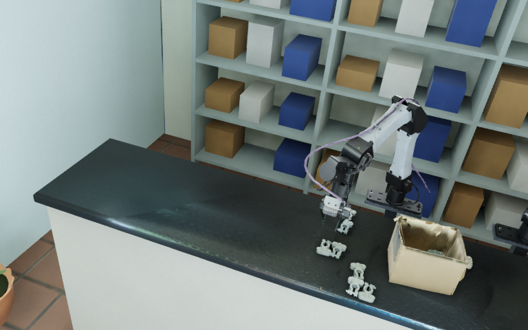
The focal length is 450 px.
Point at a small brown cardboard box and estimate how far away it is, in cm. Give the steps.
Pixel: (403, 247)
Endpoints: (388, 246), (467, 264)
Apparent size = sqrt((467 - 388)^2 + (264 - 246)^2) = 81 px
True size: about 24.6 cm
Distance = focal length * true size / apparent size = 450 * 24.6 / 81 = 136.7 cm
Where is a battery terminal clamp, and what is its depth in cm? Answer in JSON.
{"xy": [365, 295], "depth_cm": 130.6}
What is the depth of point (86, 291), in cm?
181.7
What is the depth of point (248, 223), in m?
1.547
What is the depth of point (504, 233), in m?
1.602
